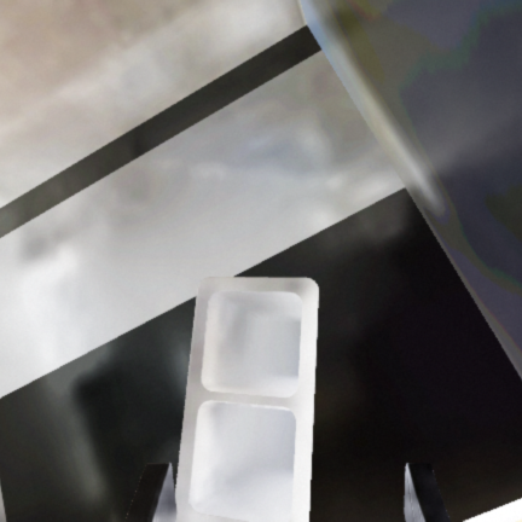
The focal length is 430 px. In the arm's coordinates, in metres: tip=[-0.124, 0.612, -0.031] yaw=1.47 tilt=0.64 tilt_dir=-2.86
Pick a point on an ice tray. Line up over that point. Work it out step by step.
Ice tray: at (231, 450)
Going straight down, the gripper lands at: (306, 455)
Offset right in the picture: about -0.041 m
Offset up in the picture: about -0.005 m
Picture right, in the arm's axes = (cos(yaw), sin(yaw)) = (cos(1.47), sin(1.47)) = (0.101, 0.995)
Picture up, in the arm's axes = (-sin(yaw), cos(yaw)) = (-0.995, 0.101)
Move = offset right * picture right + offset up * picture up = -0.041 * (0.101, 0.995) + (-0.005) * (-0.995, 0.101) = (0.001, -0.041) m
Target = tip + move = (-0.124, 0.612) + (0.001, -0.041) = (-0.123, 0.571) m
Length of the move = sqrt(0.001^2 + (-0.041)^2) = 0.041 m
Already lined up (within 0.02 m)? 0.041 >= 0.02, so no
